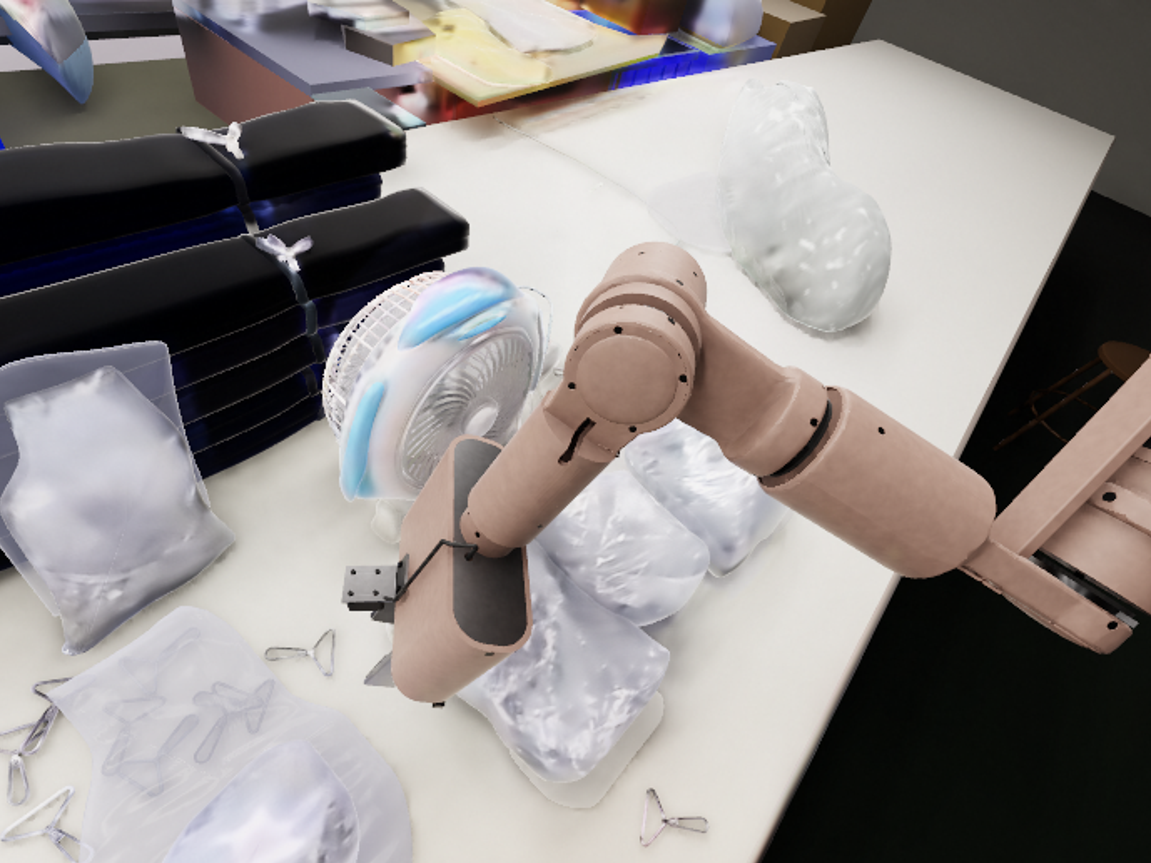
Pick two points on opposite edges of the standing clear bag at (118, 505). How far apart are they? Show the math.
Real span ≈ 23.8 cm
Edge pixels: (19, 360), (175, 589)
Span in the image = √((175 − 19)² + (589 − 360)²) = 277 px
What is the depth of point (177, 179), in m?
0.571
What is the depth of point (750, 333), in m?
1.082
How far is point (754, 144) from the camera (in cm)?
131.6
